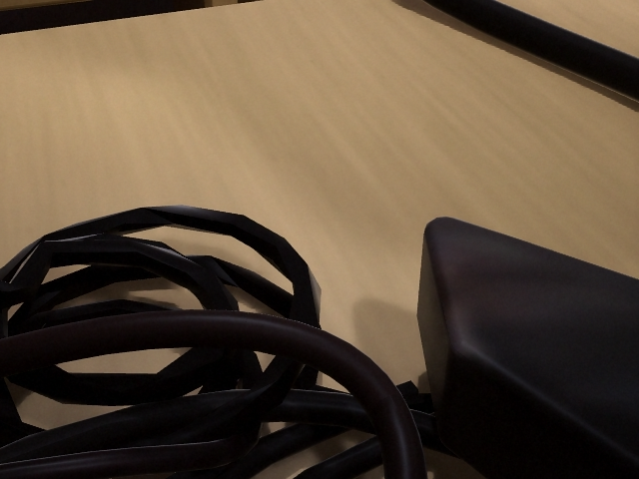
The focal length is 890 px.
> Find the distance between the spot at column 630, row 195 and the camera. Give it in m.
0.341
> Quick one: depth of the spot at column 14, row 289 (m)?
0.234
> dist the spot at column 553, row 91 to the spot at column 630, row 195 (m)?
0.095
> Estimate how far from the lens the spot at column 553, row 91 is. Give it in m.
0.419
